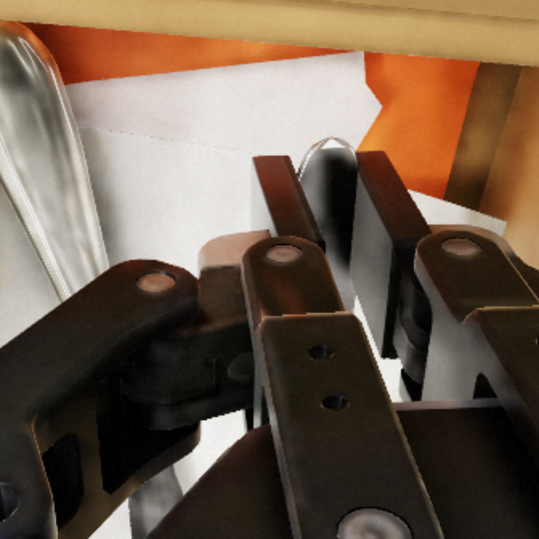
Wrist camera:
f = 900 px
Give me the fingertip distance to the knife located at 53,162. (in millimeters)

56 millimetres

